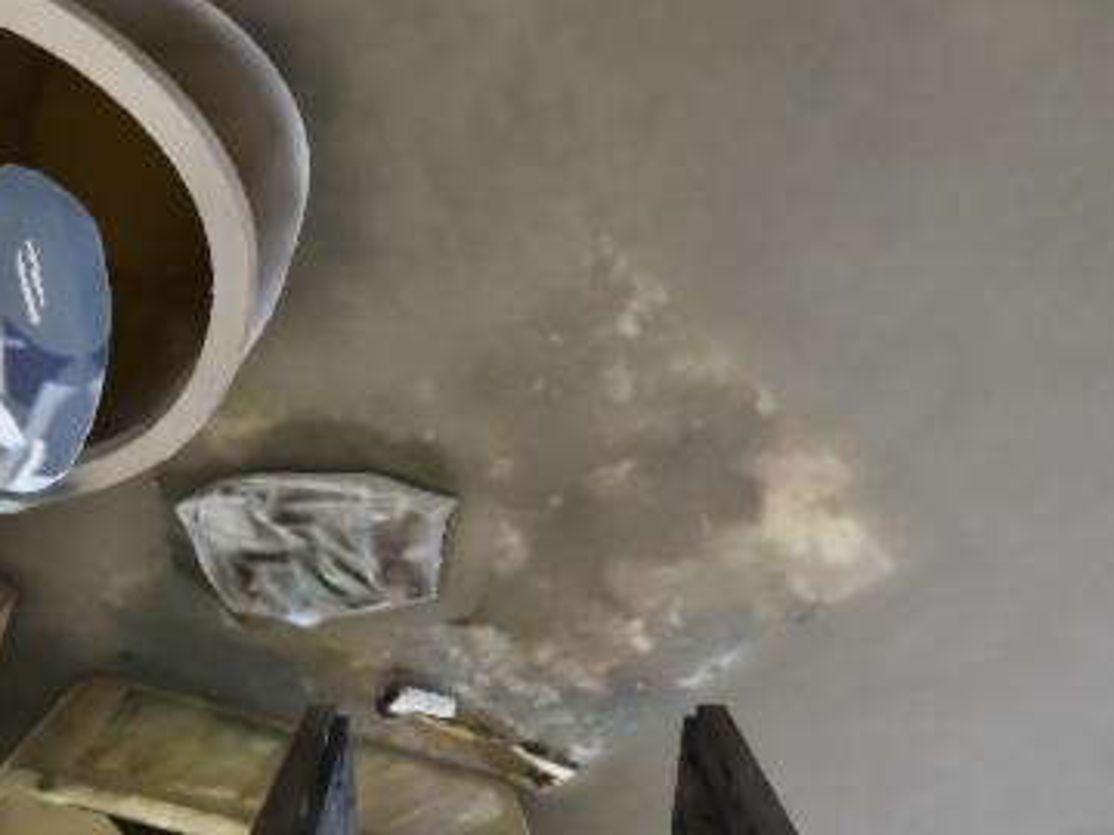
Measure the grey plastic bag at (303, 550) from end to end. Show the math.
Actual size ≈ 23.4 cm
Endpoints: (195, 550), (438, 550)
Size in pixels = 438 - 195 = 243 px
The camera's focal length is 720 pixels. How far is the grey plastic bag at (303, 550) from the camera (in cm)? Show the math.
Distance = focal length * actual size / size in pixels = 720 * 23.4 / 243 = 69.3 cm
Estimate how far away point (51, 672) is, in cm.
83.3
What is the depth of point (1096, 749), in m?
0.95
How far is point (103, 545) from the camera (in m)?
0.72
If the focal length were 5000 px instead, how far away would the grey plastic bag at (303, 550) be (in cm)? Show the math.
Distance = focal length * actual size / size in pixels = 5000 * 23.4 / 243 = 481.5 cm
